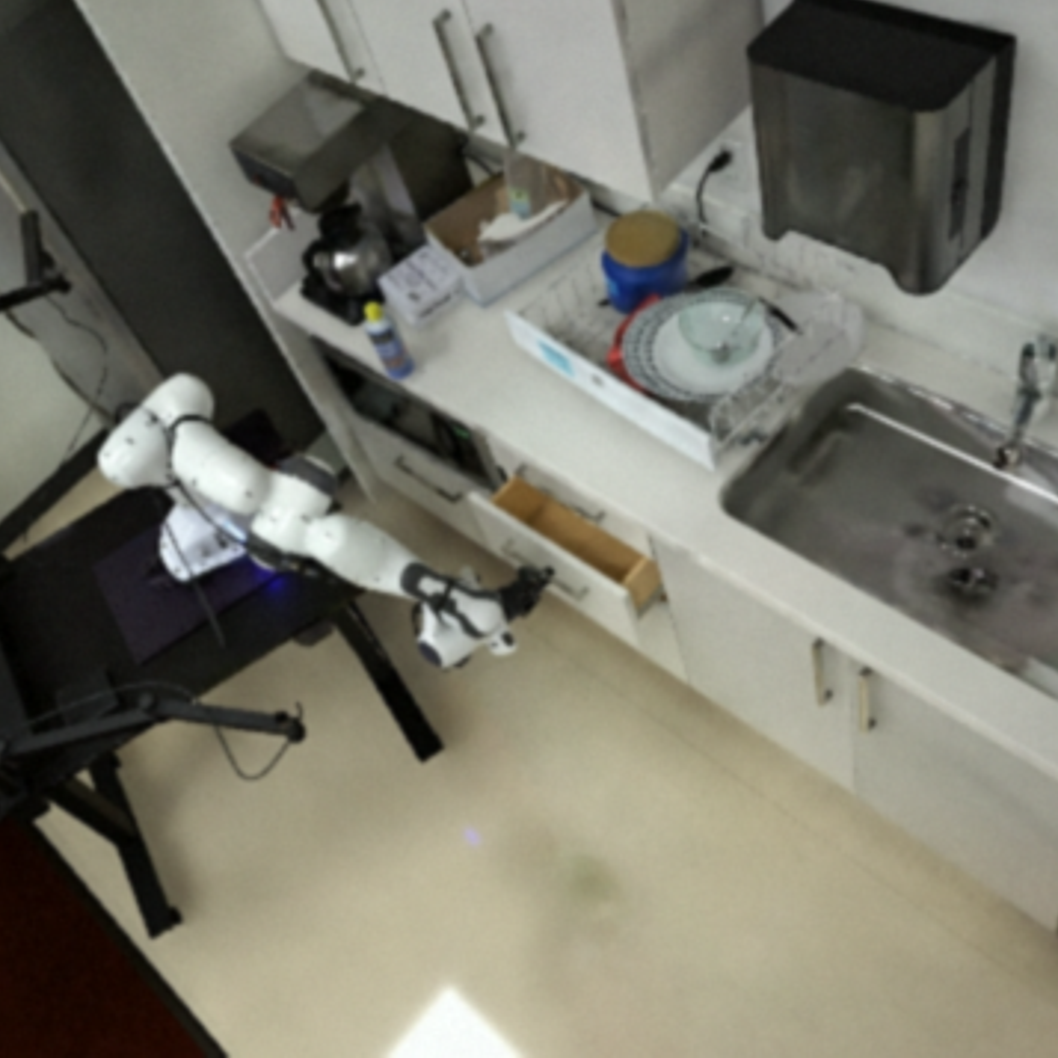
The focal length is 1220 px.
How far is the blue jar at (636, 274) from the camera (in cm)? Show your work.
Actual span ~ 17.5 cm
Edge pixels: (604, 285), (687, 259)
Span in pixels = sqrt((687 - 604)**2 + (285 - 259)**2) = 87 px
Depth = focal length * actual span / span in pixels = 1220 * 17.5 / 87 = 245.4 cm
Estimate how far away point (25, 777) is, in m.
2.396
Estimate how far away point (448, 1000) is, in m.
2.767
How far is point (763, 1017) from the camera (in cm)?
255.6
